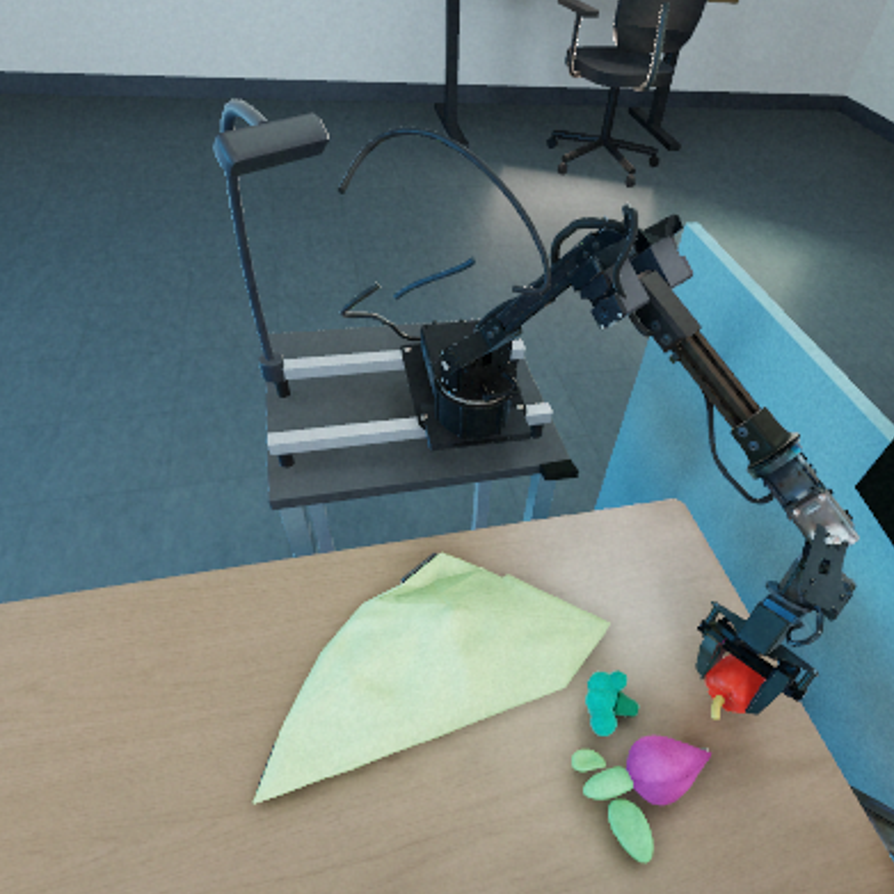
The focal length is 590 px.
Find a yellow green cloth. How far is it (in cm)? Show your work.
Location: (382, 684)
Endpoints: (385, 592), (440, 735)
Span in the image = sqrt((440 - 385)**2 + (735 - 592)**2) = 153 px
True span ~ 15.1 cm
Depth = focal length * true span / span in the image = 590 * 15.1 / 153 = 58.2 cm
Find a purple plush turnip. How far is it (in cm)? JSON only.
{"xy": [655, 771], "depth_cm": 48.6}
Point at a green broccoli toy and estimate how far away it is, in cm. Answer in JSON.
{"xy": [611, 684], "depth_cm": 54.1}
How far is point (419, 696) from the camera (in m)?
0.53
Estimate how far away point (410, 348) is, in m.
0.85
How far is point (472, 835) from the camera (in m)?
0.48
